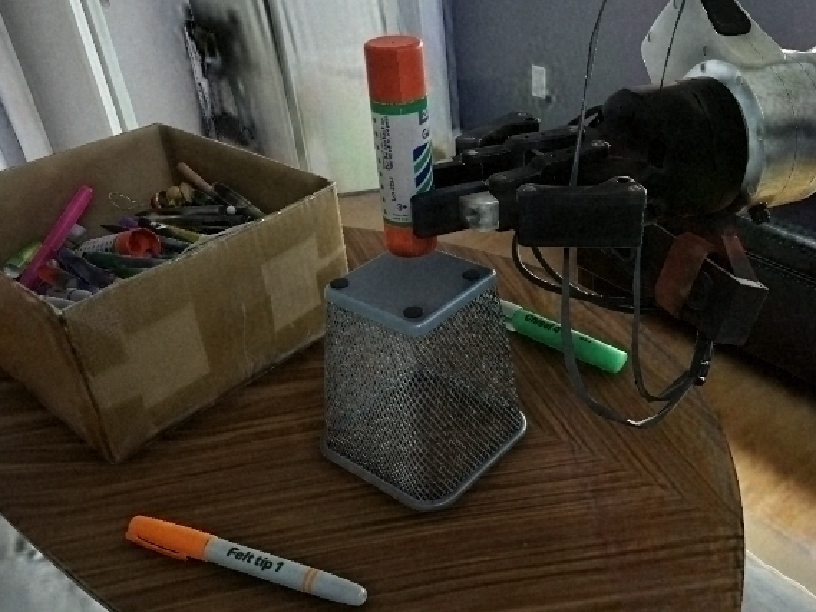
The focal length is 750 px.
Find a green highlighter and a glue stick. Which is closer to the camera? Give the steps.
Green highlighter: pixel (582, 347), depth ≈ 50.7 cm
Glue stick: pixel (399, 172), depth ≈ 34.8 cm
Depths: 34.8 < 50.7
Closer: glue stick
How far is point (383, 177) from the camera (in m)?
0.353
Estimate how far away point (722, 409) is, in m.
1.884
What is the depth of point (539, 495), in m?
0.417
